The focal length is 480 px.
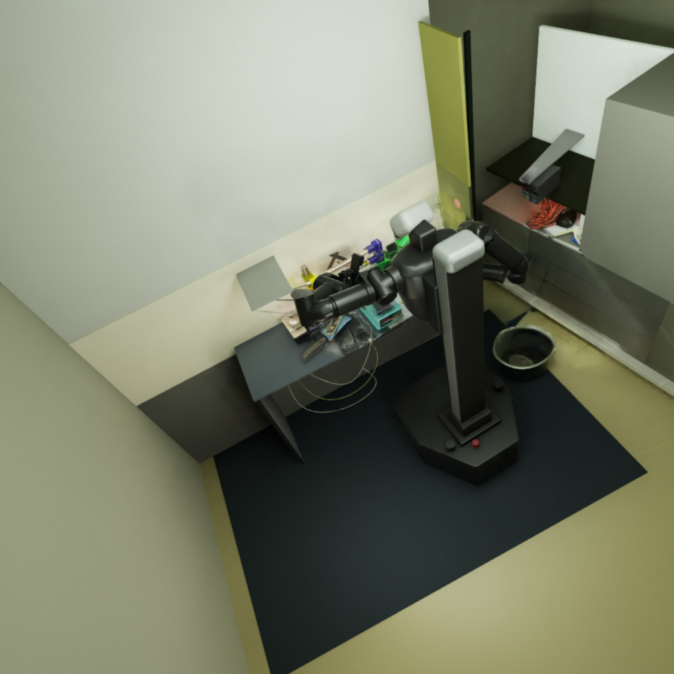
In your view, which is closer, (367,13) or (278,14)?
(278,14)

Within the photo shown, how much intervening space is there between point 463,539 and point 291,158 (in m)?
1.995

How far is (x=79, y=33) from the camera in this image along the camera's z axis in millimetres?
1461

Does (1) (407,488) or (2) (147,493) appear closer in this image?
(2) (147,493)

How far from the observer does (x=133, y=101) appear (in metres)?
1.635

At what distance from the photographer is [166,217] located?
1.944 m

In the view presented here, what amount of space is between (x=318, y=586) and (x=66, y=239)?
6.546 feet

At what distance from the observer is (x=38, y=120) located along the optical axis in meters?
1.558

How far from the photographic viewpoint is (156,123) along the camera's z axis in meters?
1.707

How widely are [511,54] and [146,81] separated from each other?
209.5 centimetres

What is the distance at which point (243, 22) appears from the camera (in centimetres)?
161.9

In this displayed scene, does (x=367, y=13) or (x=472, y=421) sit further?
(x=472, y=421)

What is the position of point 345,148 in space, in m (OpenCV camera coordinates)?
(0.039, -0.820, 2.077)

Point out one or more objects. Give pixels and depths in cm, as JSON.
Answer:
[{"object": "waste bin", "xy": [513, 342], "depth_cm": 298.1}]

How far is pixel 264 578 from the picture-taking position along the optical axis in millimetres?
2535

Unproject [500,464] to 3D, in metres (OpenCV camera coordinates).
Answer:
(0.846, 0.659, 2.472)

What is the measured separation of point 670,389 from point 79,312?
291.5 cm

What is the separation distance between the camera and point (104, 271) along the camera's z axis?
198.3 centimetres
